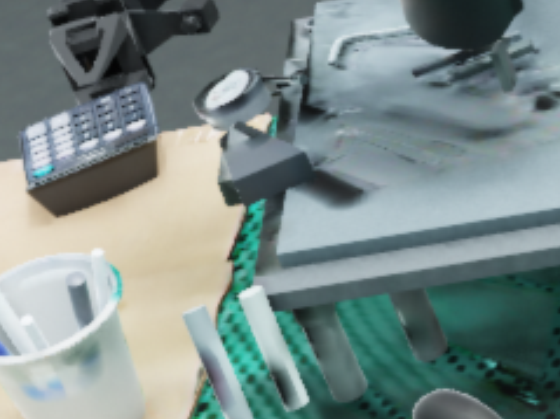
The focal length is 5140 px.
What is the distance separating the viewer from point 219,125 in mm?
4076

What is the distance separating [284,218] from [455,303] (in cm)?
17.1

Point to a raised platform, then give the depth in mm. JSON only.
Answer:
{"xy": [441, 183], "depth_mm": 3927}

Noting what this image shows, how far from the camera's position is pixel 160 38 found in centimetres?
451.1

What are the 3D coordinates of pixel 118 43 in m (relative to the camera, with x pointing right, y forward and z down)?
(-0.140, 4.455, -0.144)

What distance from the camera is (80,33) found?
14.669ft

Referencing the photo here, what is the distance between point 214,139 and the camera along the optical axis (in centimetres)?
433.3

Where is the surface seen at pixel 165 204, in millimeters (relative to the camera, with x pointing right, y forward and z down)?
(-96, 4282, -4)

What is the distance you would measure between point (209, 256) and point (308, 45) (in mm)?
192

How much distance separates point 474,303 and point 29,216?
47.9 cm

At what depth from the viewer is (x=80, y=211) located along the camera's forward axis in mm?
4317

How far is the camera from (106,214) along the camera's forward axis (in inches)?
169.34

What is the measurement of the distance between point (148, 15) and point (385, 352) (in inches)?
23.02

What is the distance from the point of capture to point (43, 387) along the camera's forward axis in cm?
398.8

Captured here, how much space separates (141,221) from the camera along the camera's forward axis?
4275 millimetres
